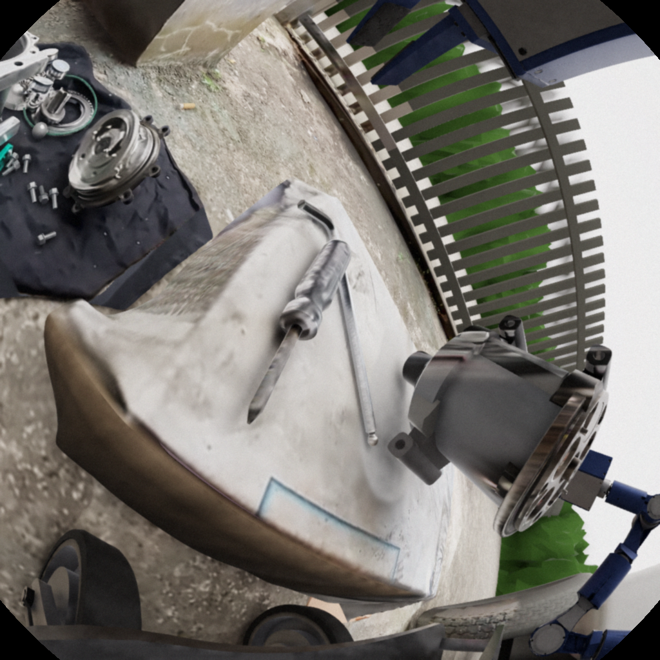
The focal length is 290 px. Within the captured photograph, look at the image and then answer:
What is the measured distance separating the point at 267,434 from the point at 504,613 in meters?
0.94

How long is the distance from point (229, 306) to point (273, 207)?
5.56 inches

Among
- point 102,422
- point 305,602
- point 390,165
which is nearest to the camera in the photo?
point 102,422

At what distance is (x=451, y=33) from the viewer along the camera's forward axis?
3.82 inches

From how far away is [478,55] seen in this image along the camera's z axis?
858 millimetres

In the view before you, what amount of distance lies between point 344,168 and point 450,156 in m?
0.66

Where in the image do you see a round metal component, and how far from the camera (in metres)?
[86, 105], 0.237 metres

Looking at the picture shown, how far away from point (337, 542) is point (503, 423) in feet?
0.45

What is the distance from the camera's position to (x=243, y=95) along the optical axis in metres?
0.61

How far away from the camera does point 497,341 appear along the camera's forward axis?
0.704 ft

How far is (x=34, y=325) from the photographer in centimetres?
20.0

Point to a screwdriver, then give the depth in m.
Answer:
(318,300), 0.179 m

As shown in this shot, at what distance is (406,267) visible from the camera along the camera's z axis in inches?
56.96

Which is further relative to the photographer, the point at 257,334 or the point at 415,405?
the point at 415,405

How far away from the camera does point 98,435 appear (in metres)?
0.10

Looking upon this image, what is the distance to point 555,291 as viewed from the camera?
1.53 m

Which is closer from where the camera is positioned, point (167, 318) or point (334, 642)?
point (167, 318)

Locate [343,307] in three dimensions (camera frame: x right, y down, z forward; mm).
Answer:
(12, -19, 246)

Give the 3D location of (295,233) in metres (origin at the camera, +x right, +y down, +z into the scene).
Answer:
(-0.026, -0.074, 0.217)
